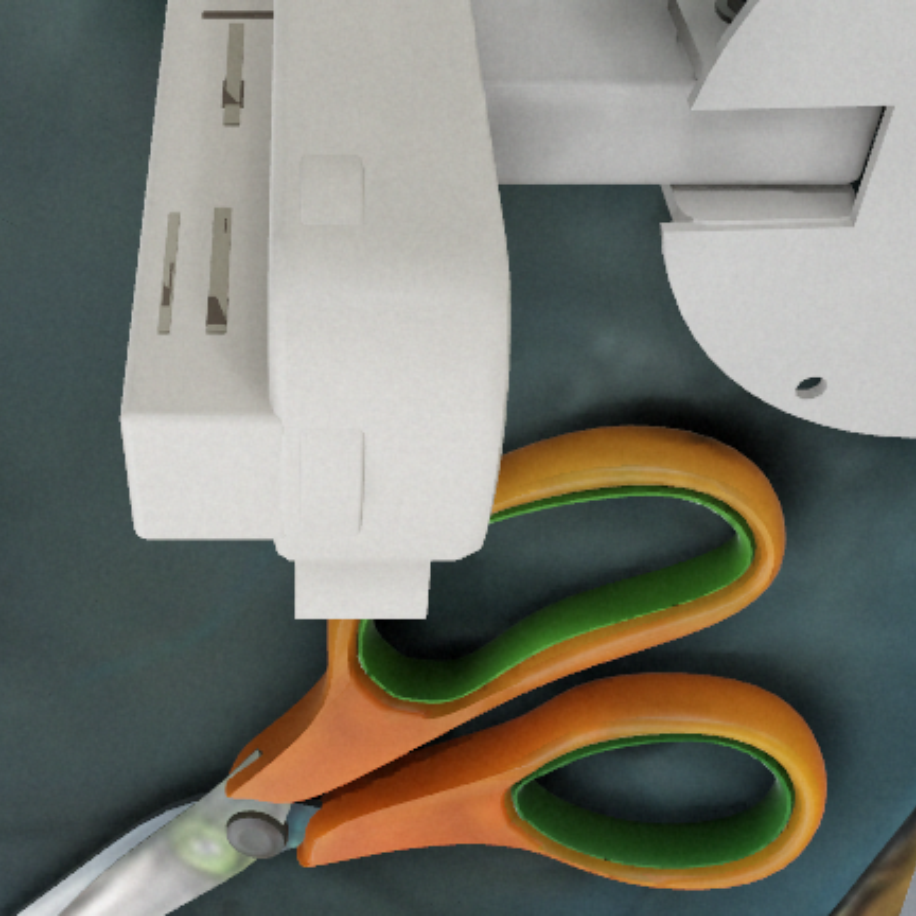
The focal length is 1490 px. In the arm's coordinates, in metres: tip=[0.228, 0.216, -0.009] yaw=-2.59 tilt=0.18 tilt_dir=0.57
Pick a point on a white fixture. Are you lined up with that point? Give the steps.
White fixture: at (274, 278)
Going straight down, the gripper lands at: (429, 394)
Error right in the image ≈ -0.013 m
Error up in the image ≈ 0.008 m
Image right, in the arm's axes = (cos(yaw), sin(yaw)) = (cos(-2.59), sin(-2.59)) = (-0.852, -0.524)
Image up, in the arm's axes = (-sin(yaw), cos(yaw)) = (0.524, -0.852)
Move = error right × image right + error up × image up = -0.013 × (-0.852, -0.524) + 0.008 × (0.524, -0.852) = (0.015, 0.000) m
Goal = tip + move = (0.228, 0.216) + (0.015, 0.000) = (0.243, 0.216) m
Distance to move = √(0.015² + 0.000²) = 0.015 m
Lined up (within 0.02 m)? 0.015 < 0.02, so yes
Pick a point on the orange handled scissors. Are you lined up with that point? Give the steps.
Orange handled scissors: at (162, 853)
Going straight down, the gripper lands at: (429, 394)
Error right in the image ≈ -0.050 m
Error up in the image ≈ -0.148 m
Image right, in the arm's axes = (cos(yaw), sin(yaw)) = (cos(-2.59), sin(-2.59)) = (-0.852, -0.524)
Image up, in the arm's axes = (-sin(yaw), cos(yaw)) = (0.524, -0.852)
Move = error right × image right + error up × image up = -0.050 × (-0.852, -0.524) + (-0.148) × (0.524, -0.852) = (-0.035, 0.152) m
Goal = tip + move = (0.228, 0.216) + (-0.035, 0.152) = (0.193, 0.368) m
Distance to move = √((-0.035)² + 0.152²) = 0.156 m
Lined up (within 0.02 m)? 0.156 ≥ 0.02, so no
